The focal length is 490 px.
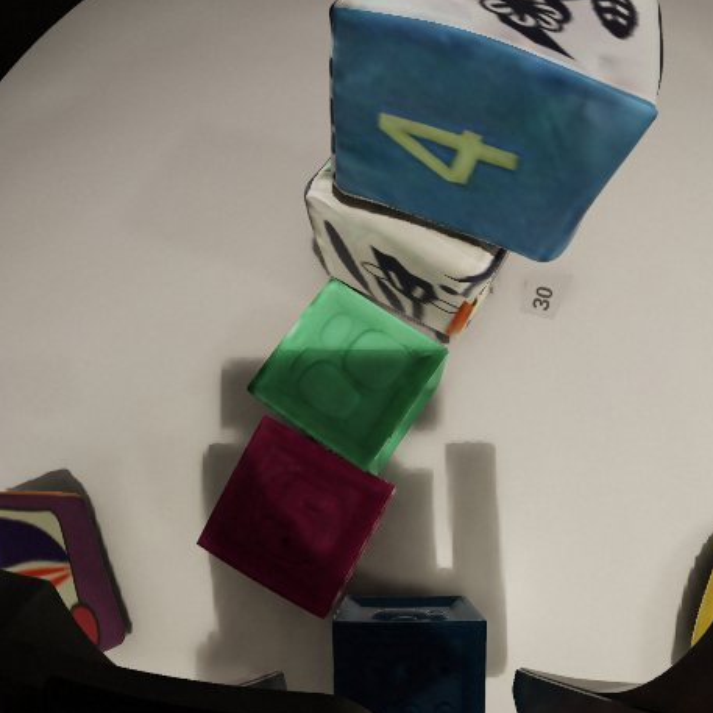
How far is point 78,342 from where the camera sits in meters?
0.25

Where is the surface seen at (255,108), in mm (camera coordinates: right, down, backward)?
(-70, -163, -295)

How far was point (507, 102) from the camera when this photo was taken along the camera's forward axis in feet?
0.33

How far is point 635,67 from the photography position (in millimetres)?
89

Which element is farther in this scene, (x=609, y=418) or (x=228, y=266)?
(x=228, y=266)

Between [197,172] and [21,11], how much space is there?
96.7cm

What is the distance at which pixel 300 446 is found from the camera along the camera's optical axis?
6.81 inches

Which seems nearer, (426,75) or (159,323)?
(426,75)

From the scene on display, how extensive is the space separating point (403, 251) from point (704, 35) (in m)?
0.42

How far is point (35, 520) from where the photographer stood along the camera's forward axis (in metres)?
0.17

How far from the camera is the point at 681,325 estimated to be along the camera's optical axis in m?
0.23

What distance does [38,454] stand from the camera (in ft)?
0.78

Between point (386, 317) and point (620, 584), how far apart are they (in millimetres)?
166

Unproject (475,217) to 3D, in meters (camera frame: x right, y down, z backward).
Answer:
(0.036, -0.043, -0.146)

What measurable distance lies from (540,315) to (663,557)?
0.453ft

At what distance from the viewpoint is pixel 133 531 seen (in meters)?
0.22

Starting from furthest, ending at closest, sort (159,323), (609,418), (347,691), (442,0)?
1. (159,323)
2. (609,418)
3. (347,691)
4. (442,0)
